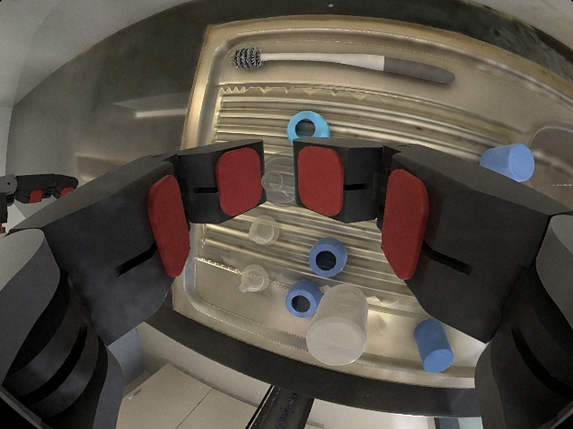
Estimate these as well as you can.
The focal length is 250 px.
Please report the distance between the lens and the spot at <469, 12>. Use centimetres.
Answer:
About 17.5 cm
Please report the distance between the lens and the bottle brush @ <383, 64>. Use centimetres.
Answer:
About 22.6 cm
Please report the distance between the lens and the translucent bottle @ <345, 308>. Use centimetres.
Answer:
About 20.3 cm
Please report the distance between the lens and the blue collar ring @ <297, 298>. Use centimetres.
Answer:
About 28.4 cm
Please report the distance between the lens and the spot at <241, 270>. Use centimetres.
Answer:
About 33.3 cm
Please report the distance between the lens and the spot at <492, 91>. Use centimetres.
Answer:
About 20.1 cm
